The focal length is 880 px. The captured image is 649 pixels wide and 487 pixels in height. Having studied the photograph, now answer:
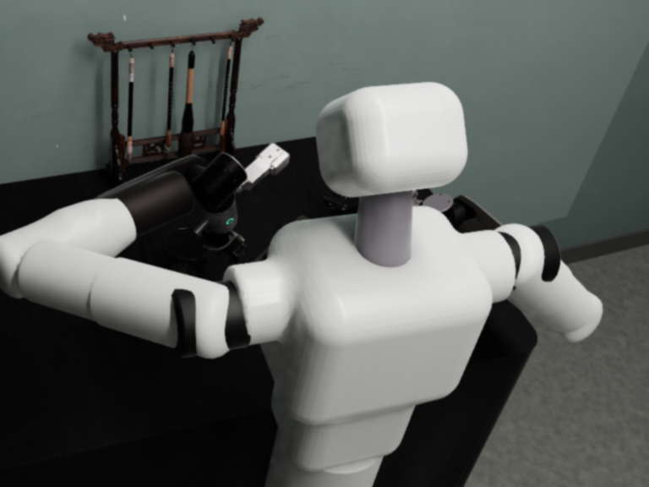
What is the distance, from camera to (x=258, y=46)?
1.878 m

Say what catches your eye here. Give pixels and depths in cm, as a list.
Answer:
- dark brown brush rack (248,25): 175.4 cm
- thin black brush (168,116): 180.8 cm

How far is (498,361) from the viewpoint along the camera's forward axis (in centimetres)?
171.9

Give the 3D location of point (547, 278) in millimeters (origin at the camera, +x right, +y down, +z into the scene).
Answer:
(305, 48, 1210)

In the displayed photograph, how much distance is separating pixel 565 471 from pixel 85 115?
1592 millimetres

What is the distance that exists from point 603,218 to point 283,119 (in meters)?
1.401

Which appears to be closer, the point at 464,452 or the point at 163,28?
the point at 163,28

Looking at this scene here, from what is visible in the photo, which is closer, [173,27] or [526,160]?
[173,27]

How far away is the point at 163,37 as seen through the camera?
1764 mm

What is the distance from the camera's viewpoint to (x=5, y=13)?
1.592m

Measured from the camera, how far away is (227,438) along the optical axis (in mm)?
1557

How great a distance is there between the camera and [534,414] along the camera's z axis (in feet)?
8.421

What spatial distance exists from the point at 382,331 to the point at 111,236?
42.6 centimetres

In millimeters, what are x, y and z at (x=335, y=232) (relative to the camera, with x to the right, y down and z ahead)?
(14, -13, 1105)

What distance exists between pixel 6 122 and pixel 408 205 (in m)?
1.024

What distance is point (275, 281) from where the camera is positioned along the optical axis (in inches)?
41.59

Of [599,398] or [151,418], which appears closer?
[151,418]

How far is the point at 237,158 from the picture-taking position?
6.629 ft
